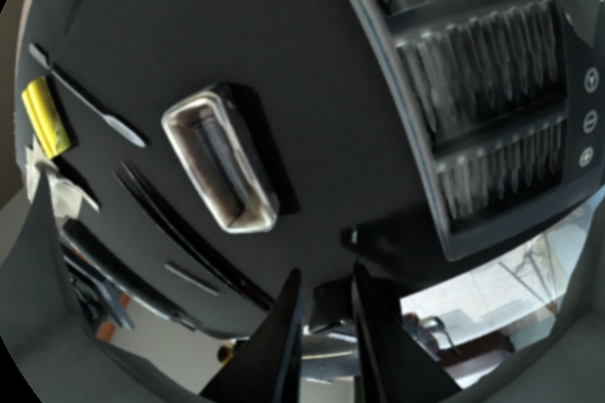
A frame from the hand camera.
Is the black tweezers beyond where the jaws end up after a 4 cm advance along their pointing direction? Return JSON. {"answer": false}
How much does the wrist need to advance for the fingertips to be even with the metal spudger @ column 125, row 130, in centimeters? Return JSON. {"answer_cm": 2.7}
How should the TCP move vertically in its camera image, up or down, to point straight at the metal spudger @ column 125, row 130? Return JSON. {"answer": "up"}
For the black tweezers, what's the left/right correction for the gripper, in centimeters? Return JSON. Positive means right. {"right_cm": -8.8}
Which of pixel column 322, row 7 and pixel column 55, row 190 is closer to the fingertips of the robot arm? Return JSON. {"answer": "pixel column 322, row 7"}
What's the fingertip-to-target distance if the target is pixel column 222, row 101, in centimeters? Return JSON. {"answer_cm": 7.9}
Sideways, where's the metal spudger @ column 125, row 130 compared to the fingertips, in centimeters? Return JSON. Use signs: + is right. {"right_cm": -9.8}
